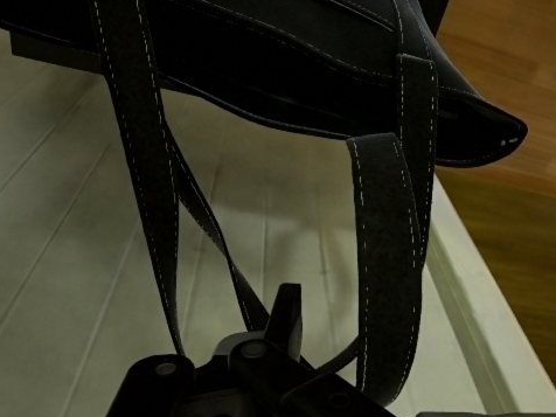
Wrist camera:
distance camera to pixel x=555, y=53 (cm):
110
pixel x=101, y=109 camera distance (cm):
89
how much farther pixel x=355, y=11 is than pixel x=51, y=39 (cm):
6
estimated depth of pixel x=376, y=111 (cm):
60
